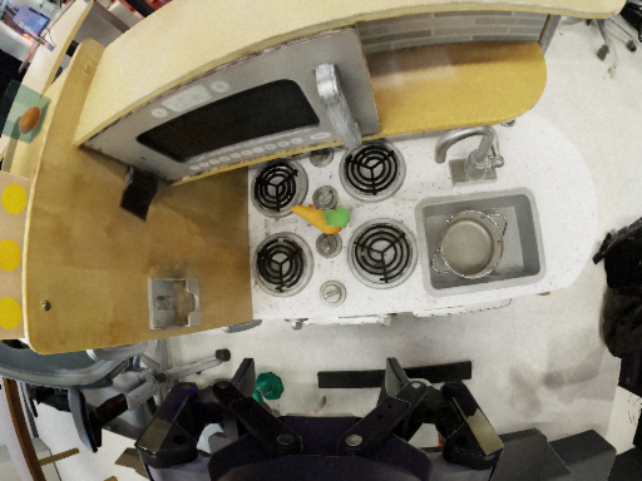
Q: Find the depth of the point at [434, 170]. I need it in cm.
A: Close to 53 centimeters.
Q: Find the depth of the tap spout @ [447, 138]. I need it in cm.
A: Close to 36 centimeters.
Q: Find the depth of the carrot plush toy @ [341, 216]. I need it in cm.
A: Close to 53 centimeters.
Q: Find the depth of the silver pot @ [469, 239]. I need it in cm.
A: Close to 56 centimeters.
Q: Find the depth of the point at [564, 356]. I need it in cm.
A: Close to 82 centimeters.
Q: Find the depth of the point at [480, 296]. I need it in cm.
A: Close to 48 centimeters.
